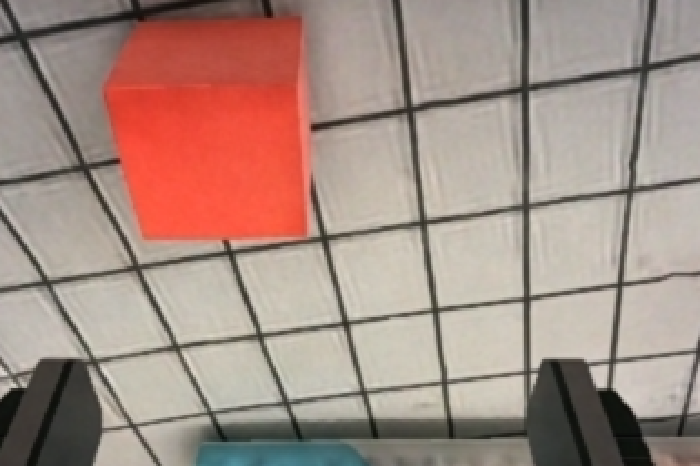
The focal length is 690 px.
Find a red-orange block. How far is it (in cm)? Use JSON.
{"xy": [212, 85], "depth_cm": 17.6}
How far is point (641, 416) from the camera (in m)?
0.341
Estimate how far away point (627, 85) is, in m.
0.226
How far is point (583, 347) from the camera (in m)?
0.308
